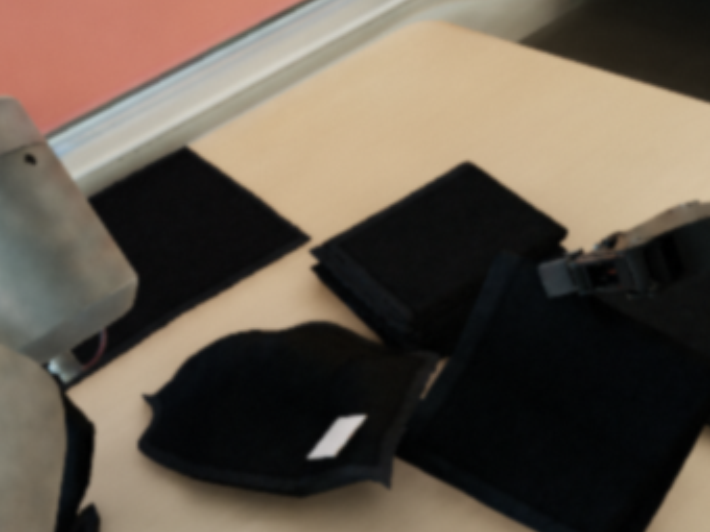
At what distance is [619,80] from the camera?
0.890m

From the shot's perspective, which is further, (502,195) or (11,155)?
(502,195)

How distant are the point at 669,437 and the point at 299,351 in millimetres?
264

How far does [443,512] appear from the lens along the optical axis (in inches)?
20.18

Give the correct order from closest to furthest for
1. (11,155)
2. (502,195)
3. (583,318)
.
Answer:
(11,155)
(583,318)
(502,195)

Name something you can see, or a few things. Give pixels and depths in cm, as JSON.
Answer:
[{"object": "folded black towel", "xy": [606, 395], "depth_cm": 45.5}]

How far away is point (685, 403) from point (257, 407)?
0.987 feet

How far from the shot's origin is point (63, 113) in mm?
965

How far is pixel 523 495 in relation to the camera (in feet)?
1.564

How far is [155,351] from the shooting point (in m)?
0.714

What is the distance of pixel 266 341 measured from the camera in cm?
59.8

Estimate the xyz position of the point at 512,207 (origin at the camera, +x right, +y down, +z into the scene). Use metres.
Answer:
(0.137, -0.049, 0.691)

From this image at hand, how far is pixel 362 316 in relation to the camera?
67.6 cm

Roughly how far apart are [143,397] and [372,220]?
0.868ft

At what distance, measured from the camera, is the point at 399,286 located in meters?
0.651

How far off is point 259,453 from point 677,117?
0.544m

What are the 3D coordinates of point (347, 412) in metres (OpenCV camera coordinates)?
(-0.005, 0.105, 0.542)
